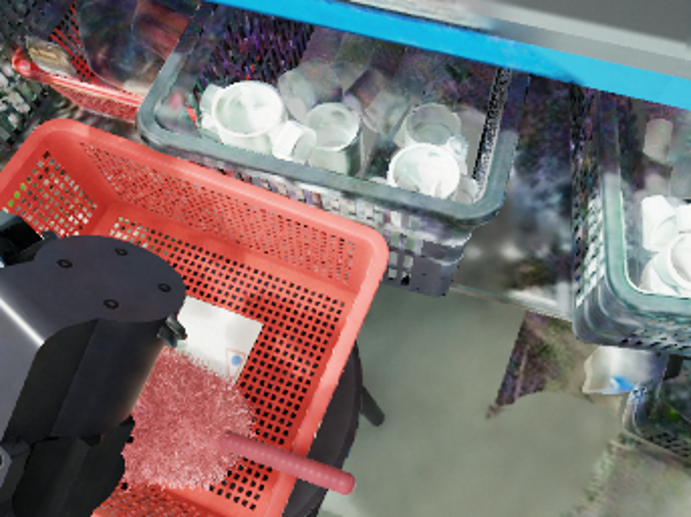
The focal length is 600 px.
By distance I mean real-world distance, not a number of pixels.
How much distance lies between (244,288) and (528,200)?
380 mm

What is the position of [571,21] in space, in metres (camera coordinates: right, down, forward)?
(0.136, -0.143, 0.332)

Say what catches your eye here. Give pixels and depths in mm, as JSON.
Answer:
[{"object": "red mesh basket", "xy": [200, 322], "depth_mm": 612}]

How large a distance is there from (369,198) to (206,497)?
0.983ft

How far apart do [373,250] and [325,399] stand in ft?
0.40

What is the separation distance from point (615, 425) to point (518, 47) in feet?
3.28

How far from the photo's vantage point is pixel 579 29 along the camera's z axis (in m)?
0.33

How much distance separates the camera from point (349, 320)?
0.47 metres

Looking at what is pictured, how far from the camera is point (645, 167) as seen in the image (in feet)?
2.15

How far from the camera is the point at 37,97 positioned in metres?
0.83

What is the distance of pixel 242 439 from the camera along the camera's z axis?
45.0 cm

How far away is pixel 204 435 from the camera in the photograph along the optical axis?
17.68 inches

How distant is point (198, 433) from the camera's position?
451 mm

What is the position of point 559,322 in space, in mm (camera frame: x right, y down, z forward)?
(455, 129, 1223)

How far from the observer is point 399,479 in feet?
3.72
